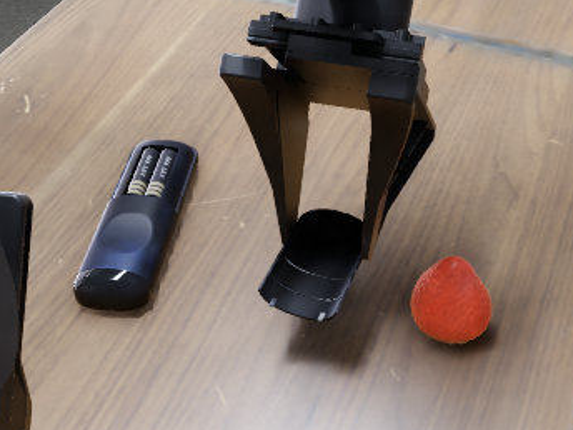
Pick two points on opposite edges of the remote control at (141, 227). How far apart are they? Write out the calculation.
Physical span: about 4.2 cm
Opposite edges: (103, 212), (171, 239)
Apparent span = sqrt((171 - 103)^2 + (239 - 212)^2) = 73 px
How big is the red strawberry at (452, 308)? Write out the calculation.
Physical span: about 4.3 cm
Opposite edges: (427, 270), (473, 338)
Apparent span = sqrt((473 - 427)^2 + (338 - 270)^2) = 82 px
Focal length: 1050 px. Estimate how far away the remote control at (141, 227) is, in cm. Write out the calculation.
Distance = focal length * physical span / apparent span = 1050 * 4.2 / 73 = 60.4 cm
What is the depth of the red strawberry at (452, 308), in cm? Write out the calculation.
Distance = focal length * physical span / apparent span = 1050 * 4.3 / 82 = 55.1 cm
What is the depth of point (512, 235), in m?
0.627
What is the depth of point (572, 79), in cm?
75.3
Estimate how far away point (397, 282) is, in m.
0.595
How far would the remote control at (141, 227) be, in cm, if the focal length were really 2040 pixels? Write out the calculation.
Distance = focal length * physical span / apparent span = 2040 * 4.2 / 73 = 117.4 cm
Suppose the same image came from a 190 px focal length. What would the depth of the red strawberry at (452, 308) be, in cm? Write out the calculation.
Distance = focal length * physical span / apparent span = 190 * 4.3 / 82 = 10.0 cm
